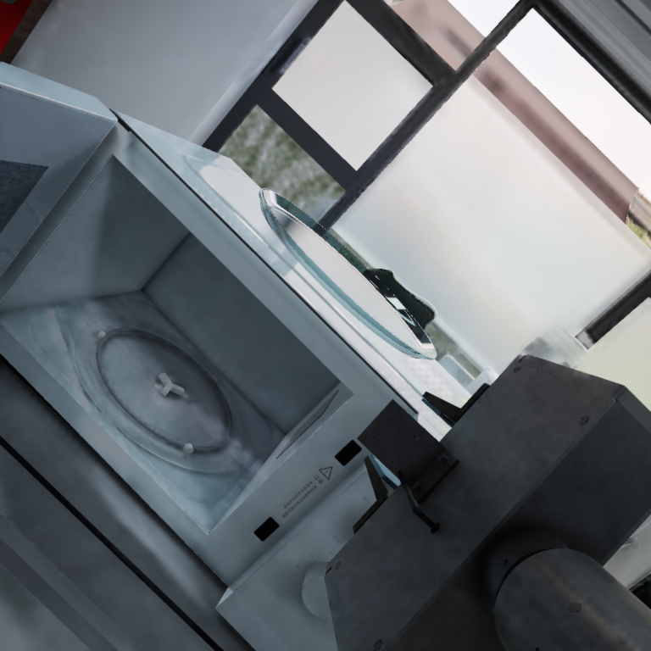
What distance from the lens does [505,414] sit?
0.824ft

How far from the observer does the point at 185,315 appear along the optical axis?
29.43 inches

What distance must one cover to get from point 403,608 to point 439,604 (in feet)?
0.048

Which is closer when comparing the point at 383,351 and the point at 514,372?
the point at 514,372

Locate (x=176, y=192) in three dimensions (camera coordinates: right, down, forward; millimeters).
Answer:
(-122, -108, 450)

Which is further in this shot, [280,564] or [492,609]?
[280,564]

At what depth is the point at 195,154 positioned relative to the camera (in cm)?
55.9

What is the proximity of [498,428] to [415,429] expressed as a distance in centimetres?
4.2

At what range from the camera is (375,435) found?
10.88 inches

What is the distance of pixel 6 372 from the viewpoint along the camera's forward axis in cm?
52.1

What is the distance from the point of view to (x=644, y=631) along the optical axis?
140 millimetres

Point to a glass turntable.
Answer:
(322,260)

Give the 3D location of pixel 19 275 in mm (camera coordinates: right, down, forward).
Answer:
(-272, -44, 490)

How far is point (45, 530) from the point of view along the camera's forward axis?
1.401 feet

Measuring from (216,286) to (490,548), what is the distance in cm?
58.5

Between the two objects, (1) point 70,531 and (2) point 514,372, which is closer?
(2) point 514,372

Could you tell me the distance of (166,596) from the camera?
1.518 feet

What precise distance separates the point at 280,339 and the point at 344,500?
32.8 cm
